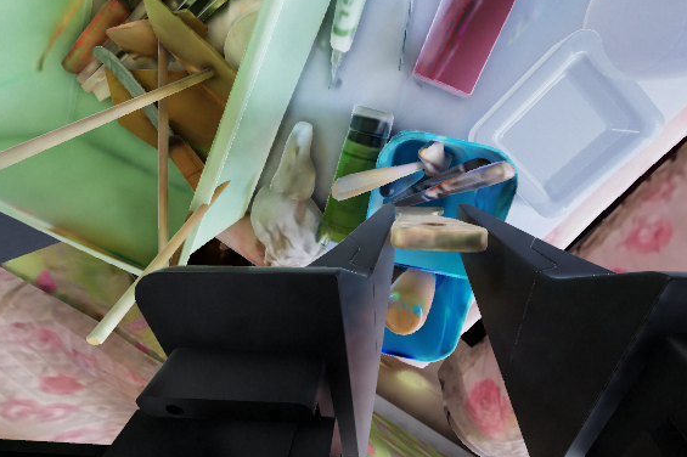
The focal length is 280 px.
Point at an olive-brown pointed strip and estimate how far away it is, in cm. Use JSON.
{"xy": [185, 38], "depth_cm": 23.3}
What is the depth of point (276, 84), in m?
0.23
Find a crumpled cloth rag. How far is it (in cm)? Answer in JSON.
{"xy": [296, 216], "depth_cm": 27.5}
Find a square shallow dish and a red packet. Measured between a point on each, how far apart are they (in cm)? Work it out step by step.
Square shallow dish: at (604, 124), depth ≈ 25.7 cm
Red packet: at (478, 18), depth ≈ 22.5 cm
Offset across the image ≈ 15.1 cm
Depth offset = 25.7 − 22.5 = 3.2 cm
Total distance = √(offset across the image² + depth offset²) = √(15.1² + 3.2²) = 15.4 cm
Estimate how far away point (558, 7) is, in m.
0.24
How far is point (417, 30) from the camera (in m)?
0.25
